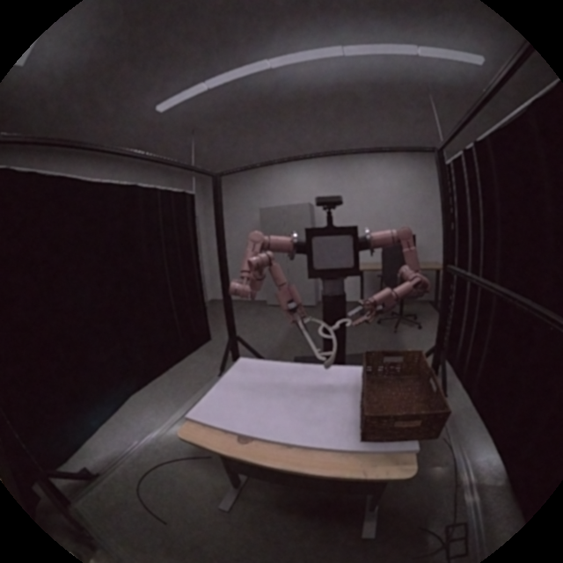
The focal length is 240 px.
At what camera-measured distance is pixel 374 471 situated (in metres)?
0.468

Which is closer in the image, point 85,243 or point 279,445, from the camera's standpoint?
point 279,445

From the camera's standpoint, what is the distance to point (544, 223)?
1.989 feet

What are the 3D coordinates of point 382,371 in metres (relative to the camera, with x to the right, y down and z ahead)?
(0.423, 0.378, 0.886)

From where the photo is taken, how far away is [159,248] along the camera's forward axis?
7.032 ft

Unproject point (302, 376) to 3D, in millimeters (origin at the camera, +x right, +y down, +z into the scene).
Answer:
(90, 418, 980)

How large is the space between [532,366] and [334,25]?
2407mm

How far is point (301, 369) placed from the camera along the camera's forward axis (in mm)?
1046

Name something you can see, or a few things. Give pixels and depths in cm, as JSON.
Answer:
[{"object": "brown wicker basket", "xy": [413, 411], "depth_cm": 64.0}, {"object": "plastic clothes hanger", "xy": [326, 366], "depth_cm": 69.7}]

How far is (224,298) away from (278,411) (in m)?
1.589

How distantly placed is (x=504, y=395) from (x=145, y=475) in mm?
2209

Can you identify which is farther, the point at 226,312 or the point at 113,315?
the point at 226,312

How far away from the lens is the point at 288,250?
129.8cm

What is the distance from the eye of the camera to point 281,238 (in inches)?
50.82

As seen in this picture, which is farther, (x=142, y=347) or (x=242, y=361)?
(x=142, y=347)

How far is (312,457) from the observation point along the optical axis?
556 mm

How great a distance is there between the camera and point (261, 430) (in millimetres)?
670

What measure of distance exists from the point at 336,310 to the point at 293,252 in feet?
1.347
